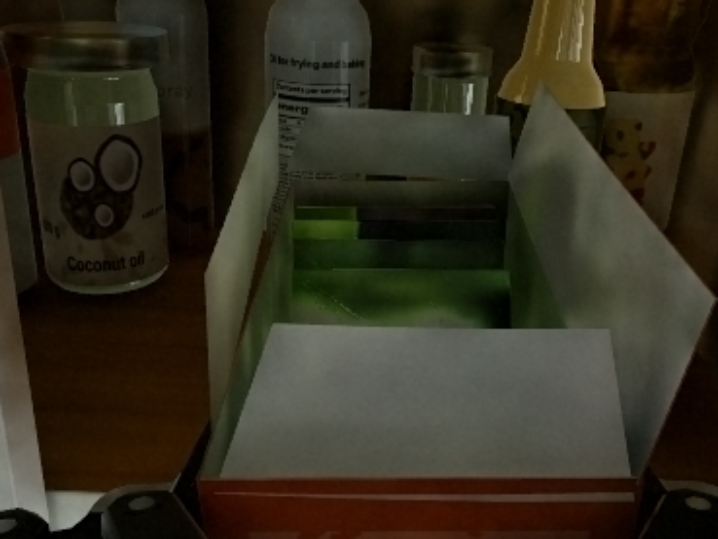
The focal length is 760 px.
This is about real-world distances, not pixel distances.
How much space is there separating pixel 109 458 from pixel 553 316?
0.188 meters

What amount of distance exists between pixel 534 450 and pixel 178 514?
0.184ft

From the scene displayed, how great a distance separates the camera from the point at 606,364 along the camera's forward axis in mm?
121

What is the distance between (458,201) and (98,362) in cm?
19.8

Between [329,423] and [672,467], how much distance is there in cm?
22.2

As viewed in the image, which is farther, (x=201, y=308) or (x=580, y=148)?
(x=201, y=308)

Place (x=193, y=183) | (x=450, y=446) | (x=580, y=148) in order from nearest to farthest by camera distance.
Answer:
1. (x=450, y=446)
2. (x=580, y=148)
3. (x=193, y=183)

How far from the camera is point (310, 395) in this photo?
0.401 ft

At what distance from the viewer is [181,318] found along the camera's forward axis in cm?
39.7

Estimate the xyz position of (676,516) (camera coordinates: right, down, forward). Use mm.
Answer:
(48, 37, 112)

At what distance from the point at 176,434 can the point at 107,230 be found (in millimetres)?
142

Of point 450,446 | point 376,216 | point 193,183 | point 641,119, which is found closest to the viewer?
point 450,446

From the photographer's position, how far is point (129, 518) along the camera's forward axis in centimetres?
11.4

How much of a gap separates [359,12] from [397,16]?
0.122 m

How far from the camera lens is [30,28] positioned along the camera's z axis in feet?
1.256

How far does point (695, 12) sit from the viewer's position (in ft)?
1.173

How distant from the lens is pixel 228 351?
5.38 inches

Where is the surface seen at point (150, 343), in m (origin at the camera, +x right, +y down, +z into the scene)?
(-0.101, 0.036, 0.371)

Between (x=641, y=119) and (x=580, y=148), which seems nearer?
(x=580, y=148)

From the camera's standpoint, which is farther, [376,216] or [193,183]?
[193,183]

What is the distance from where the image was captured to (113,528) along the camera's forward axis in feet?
0.369

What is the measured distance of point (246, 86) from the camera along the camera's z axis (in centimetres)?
48.3

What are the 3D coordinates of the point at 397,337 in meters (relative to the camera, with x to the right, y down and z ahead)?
(0.006, 0.011, 0.123)
